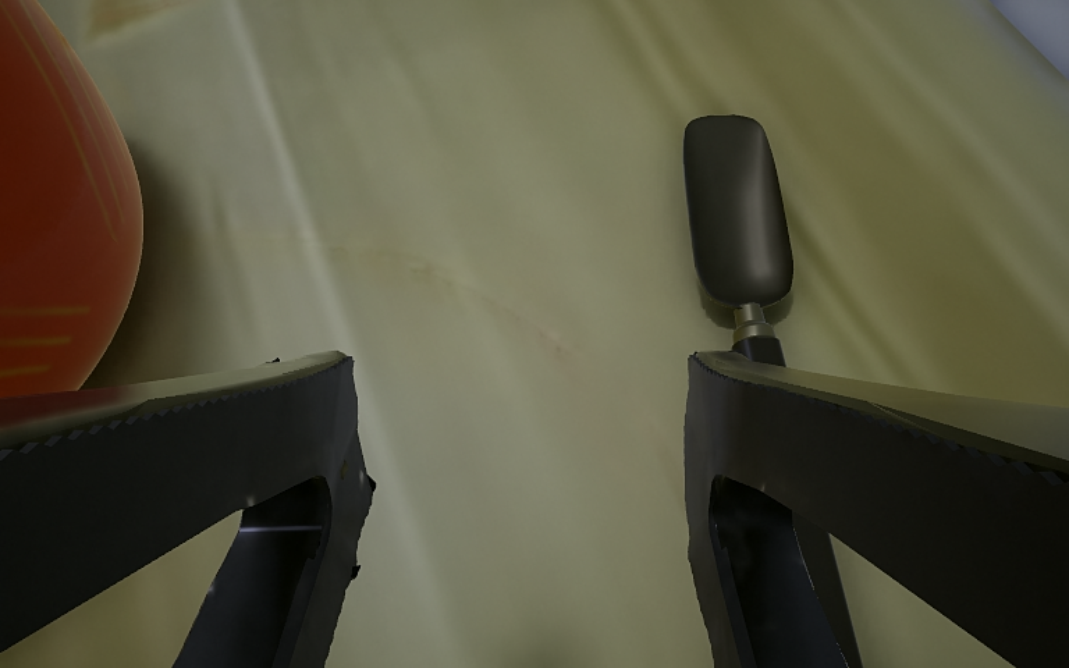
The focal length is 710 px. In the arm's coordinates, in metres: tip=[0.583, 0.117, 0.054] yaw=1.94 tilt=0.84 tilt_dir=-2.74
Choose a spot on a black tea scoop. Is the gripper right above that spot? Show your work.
Black tea scoop: at (720, 216)
Going straight down, the gripper lands at: (540, 532)
Error right in the image ~ 0.041 m
Error up in the image ~ 0.068 m
Image right, in the arm's axes = (cos(yaw), sin(yaw)) = (cos(1.94), sin(1.94)) = (-0.361, 0.933)
Image up, in the arm's axes = (-sin(yaw), cos(yaw)) = (-0.933, -0.361)
Move = error right * image right + error up * image up = 0.041 * (-0.361, 0.933) + 0.068 * (-0.933, -0.361) = (-0.078, 0.014) m
Target = tip + move = (0.583, 0.117) + (-0.078, 0.014) = (0.505, 0.131) m
Distance to move = sqrt((-0.078)**2 + 0.014**2) = 0.079 m
Lined up (within 0.02 m)? 0.079 >= 0.02, so no
